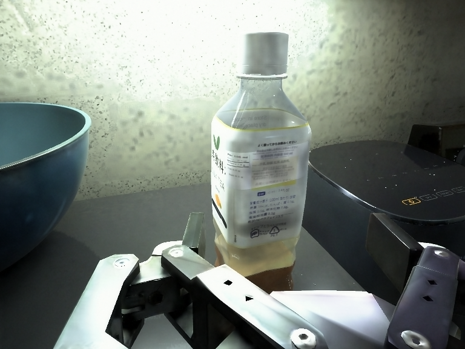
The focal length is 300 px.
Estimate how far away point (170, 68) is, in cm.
45.4
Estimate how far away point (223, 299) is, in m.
0.082
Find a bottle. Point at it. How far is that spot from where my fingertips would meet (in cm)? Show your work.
Where the fingertips would meet: at (282, 219), depth ≈ 17.0 cm
Bottle: at (263, 170), depth ≈ 18.3 cm
Forward = object depth - fingertip depth = 18.3 - 17.0 = 1.3 cm
Right of the fingertips ≈ -1.0 cm
Down from the fingertips ≈ -2.8 cm
Straight-line distance = sqrt(forward^2 + right^2 + down^2) = sqrt(1.3^2 + (-1.0)^2 + (-2.8)^2) = 3.2 cm
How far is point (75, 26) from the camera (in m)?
0.393
